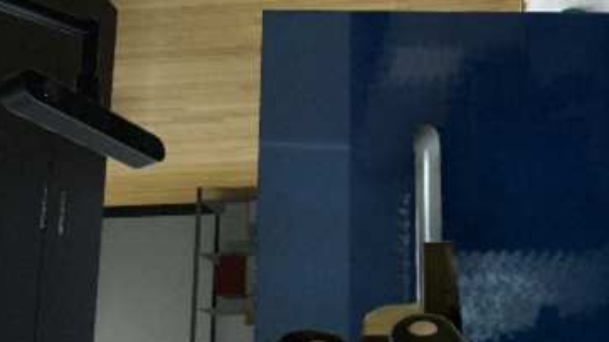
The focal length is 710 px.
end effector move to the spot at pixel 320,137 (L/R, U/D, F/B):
Left: 0.062 m, up: 0.015 m, forward: 0.067 m
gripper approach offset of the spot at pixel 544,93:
0.080 m
